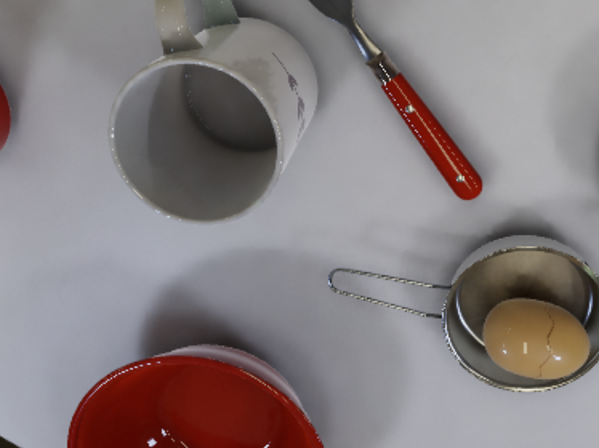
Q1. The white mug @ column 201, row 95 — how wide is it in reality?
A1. Looks like 8.8 centimeters.

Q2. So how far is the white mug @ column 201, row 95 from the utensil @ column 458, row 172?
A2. The distance is about 15.4 centimeters.

